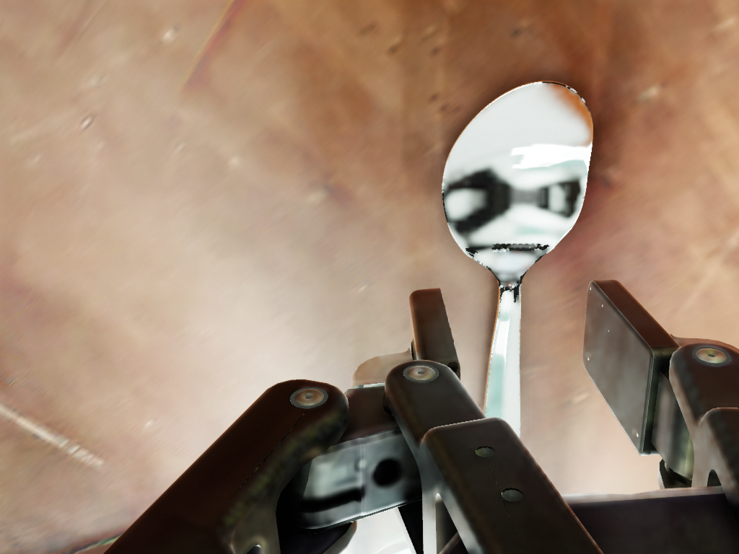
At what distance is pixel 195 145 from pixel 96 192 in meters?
0.025

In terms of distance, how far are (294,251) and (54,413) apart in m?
0.084

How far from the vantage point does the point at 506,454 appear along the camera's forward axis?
3.66 inches

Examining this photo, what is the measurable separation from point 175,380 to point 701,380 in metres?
0.130

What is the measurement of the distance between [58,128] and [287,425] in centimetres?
8.6

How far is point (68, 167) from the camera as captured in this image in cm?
16.0

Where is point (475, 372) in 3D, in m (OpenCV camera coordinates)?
(0.028, 0.025, 0.197)

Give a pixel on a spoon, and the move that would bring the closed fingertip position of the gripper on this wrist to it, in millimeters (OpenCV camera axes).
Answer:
(522, 189), offset (2, -29, -6)

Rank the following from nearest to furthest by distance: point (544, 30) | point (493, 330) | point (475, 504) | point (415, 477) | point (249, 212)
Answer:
point (475, 504), point (415, 477), point (544, 30), point (249, 212), point (493, 330)

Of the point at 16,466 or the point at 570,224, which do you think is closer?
the point at 570,224

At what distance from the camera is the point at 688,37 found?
0.484 ft

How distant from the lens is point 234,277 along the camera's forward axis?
17.7 centimetres

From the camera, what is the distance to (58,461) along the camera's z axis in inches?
8.34

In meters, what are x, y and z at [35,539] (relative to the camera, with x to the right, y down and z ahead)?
(-0.103, 0.081, 0.232)

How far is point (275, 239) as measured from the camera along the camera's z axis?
172 millimetres

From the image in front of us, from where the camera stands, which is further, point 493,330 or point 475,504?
point 493,330

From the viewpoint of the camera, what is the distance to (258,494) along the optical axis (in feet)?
0.319

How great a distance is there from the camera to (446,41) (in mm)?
147
